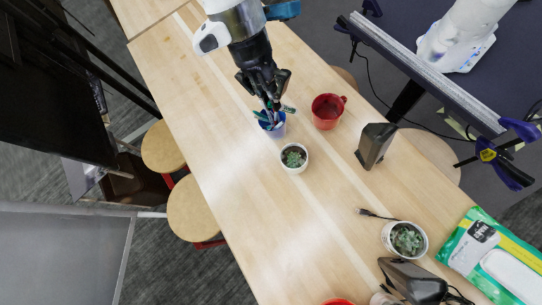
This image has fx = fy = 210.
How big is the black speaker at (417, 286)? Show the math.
Physical size ≈ 15.7 cm
Edges: (377, 261), (441, 301)
Size in pixels = sqrt((441 - 377)^2 + (301 - 261)^2) = 75 px
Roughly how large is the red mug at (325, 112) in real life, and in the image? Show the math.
Physical size ≈ 10.8 cm
Edges: (320, 129), (332, 93)
Size in pixels = sqrt((332 - 320)^2 + (129 - 93)^2) = 38 px
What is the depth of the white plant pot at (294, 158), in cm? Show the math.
Physical size ≈ 9.0 cm
Edges: (293, 142), (293, 173)
Size in pixels = 173 - 142 = 31 px
Depth = focal length * physical size / size in pixels = 210 * 9.0 / 31 = 61.0 cm
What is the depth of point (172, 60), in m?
0.885
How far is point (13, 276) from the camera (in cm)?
87.7
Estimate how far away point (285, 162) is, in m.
0.612
